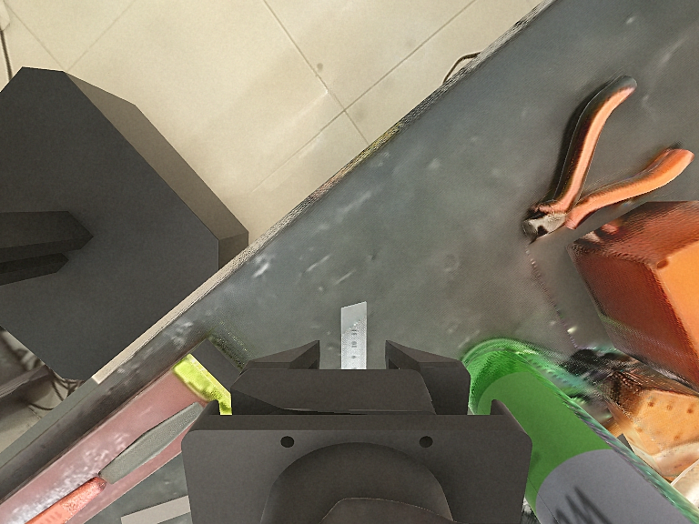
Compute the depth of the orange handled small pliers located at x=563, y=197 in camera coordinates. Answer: 17 centimetres.
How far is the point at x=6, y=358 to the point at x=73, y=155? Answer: 81 centimetres.
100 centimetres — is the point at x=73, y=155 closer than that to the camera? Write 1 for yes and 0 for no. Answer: 1
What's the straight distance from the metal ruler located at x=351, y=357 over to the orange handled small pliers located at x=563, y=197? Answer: 18 centimetres.
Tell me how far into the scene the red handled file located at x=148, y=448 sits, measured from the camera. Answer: 19 centimetres.
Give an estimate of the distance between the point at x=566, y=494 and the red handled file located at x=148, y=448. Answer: 24 centimetres.
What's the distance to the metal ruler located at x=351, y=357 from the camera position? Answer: 21 centimetres.
